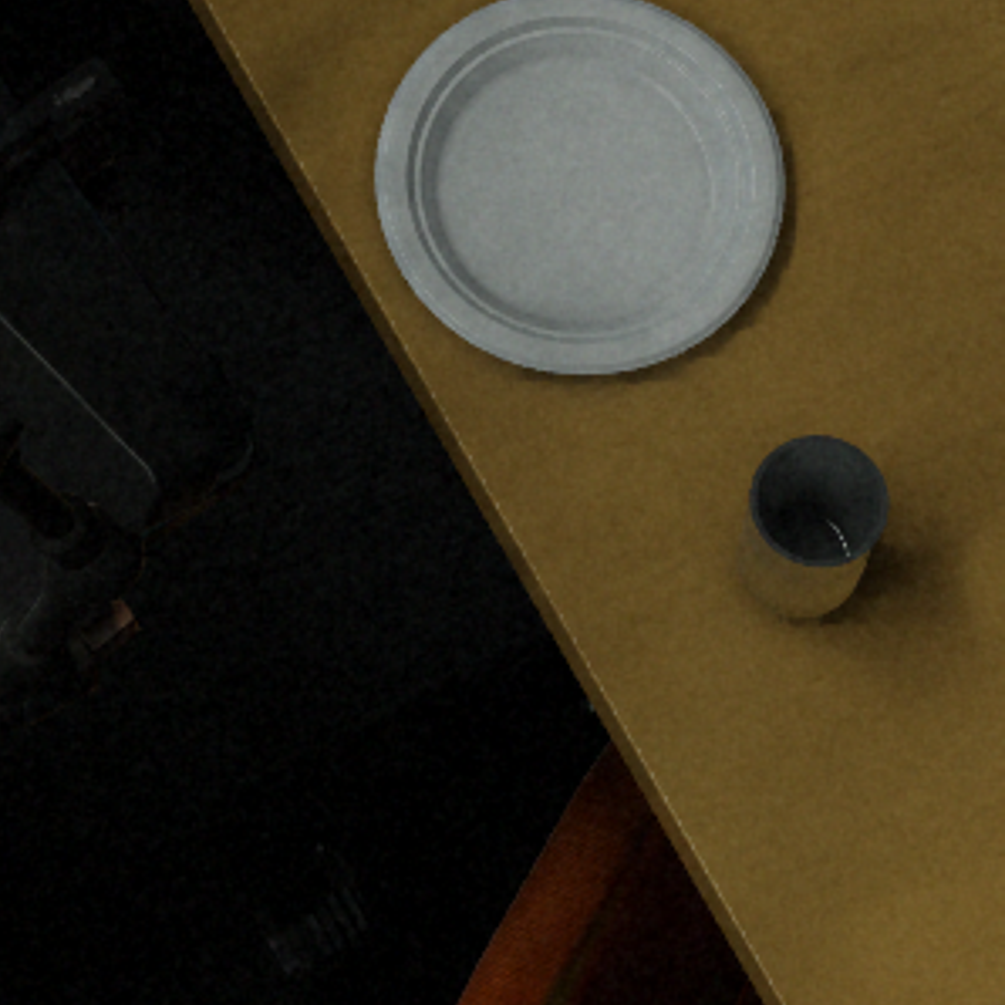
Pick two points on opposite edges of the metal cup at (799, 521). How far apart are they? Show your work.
Actual size ≈ 5.5 cm
Opposite edges: (748, 496), (867, 556)
Size in the image = √((867 − 748)² + (556 − 496)²) = 133 px
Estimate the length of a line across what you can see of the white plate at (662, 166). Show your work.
Actual size ≈ 17.5 cm
Opposite edges: (375, 182), (785, 182)
Size in the image = 785 − 375 = 410 px
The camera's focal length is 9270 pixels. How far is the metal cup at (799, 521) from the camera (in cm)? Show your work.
Distance = focal length × actual size ÷ size in the image = 9270 × 5.5 ÷ 133 = 383.3 cm
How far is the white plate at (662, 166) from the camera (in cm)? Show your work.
Distance = focal length × actual size ÷ size in the image = 9270 × 17.5 ÷ 410 = 395.7 cm
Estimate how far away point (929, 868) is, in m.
3.88
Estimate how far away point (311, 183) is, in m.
3.97
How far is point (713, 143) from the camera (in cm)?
397.3
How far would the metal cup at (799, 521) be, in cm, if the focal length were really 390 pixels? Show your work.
Distance = focal length × actual size ÷ size in the image = 390 × 5.5 ÷ 133 = 16.1 cm
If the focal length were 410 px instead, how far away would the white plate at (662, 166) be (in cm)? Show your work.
Distance = focal length × actual size ÷ size in the image = 410 × 17.5 ÷ 410 = 17.5 cm
